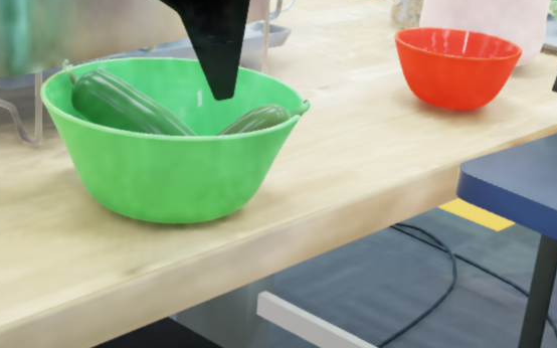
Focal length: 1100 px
### What's nearer the camera in this picture, the spot at pixel x=67, y=98 or the red bowl at x=459, y=82?
In the comparison between the spot at pixel x=67, y=98 and the red bowl at x=459, y=82, the closer to the camera is the spot at pixel x=67, y=98.

### From where the camera sits, does the spot at pixel x=200, y=155 lie nearer than the spot at pixel x=190, y=103? Write 1 for yes and 0 for no.
1

### Tell me: the spot at pixel x=536, y=11 or the spot at pixel x=156, y=213, which is nearer the camera?
Between the spot at pixel x=536, y=11 and the spot at pixel x=156, y=213, the one more in the foreground is the spot at pixel x=156, y=213.

### Next: the spot at pixel x=150, y=89 or the spot at pixel x=427, y=28, which is closer to the camera?
Between the spot at pixel x=150, y=89 and the spot at pixel x=427, y=28, the one closer to the camera is the spot at pixel x=150, y=89.

